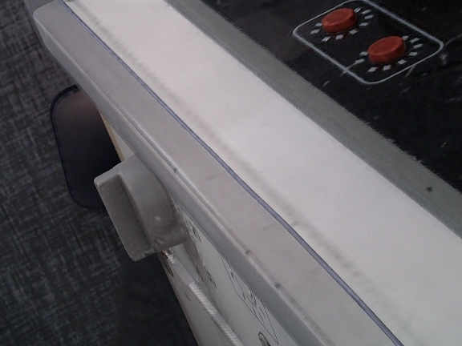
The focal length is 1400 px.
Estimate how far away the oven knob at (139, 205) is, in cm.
55.4
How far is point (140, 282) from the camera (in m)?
0.79
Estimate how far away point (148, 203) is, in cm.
54.6
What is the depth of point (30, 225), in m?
0.76
